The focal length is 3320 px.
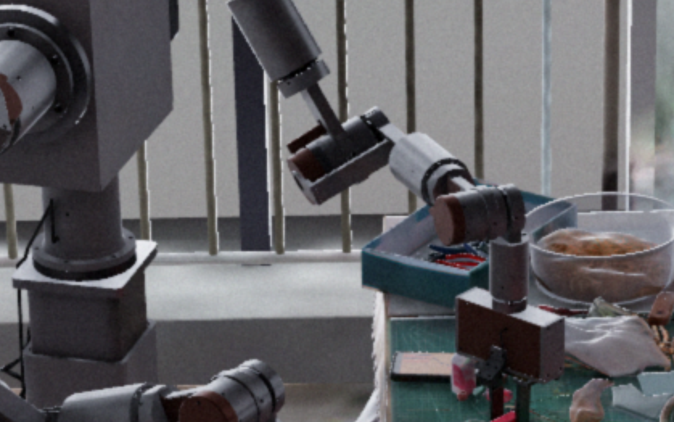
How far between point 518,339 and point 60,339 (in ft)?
1.95

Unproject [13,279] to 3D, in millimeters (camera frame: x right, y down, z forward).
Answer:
(-414, 88, 4276)

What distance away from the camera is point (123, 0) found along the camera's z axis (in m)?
4.13

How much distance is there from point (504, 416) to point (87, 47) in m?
0.80

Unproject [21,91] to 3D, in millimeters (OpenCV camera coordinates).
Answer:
(-370, -140, 3924)

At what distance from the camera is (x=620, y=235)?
192.20 inches

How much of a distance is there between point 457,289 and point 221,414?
4.587ft

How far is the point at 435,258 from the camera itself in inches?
192.77

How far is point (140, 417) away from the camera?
11.401 feet

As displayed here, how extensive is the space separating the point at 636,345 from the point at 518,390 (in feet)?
0.85

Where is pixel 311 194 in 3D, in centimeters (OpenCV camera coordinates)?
(-3.5, -2.3, 450.0)

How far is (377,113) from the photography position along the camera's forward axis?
453.9 centimetres

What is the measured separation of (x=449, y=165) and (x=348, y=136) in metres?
0.20

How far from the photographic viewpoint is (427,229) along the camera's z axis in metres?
4.96

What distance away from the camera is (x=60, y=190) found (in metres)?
4.23

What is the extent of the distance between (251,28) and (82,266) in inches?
17.87

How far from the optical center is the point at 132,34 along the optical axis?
4.18 metres

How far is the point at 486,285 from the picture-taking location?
4762mm
